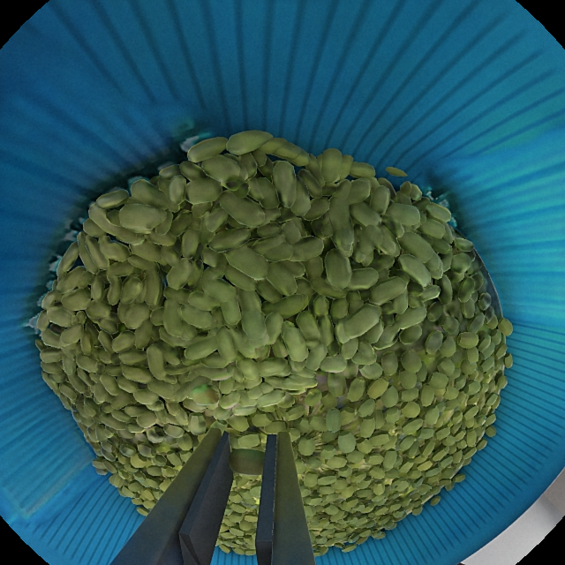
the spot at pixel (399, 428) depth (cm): 14
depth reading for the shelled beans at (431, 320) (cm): 12
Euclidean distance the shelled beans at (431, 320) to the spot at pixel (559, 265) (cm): 9
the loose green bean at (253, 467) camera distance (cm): 6
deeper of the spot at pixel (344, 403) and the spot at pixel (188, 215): spot at pixel (344, 403)
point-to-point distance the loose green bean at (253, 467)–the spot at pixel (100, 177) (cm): 12
